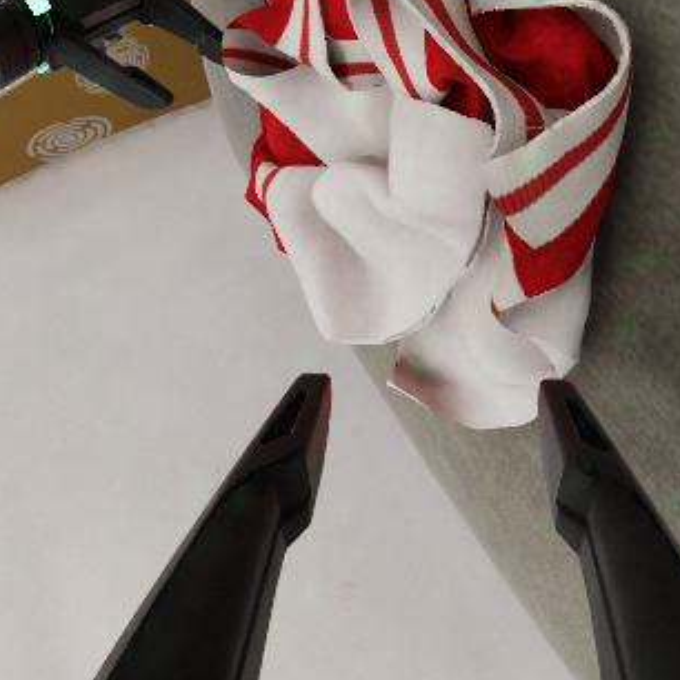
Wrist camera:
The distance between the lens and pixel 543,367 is five inches.
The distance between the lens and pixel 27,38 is eight inches.
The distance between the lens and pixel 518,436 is seven inches.
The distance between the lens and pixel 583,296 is four inches.
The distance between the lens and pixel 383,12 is four inches.
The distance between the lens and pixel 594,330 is five inches.
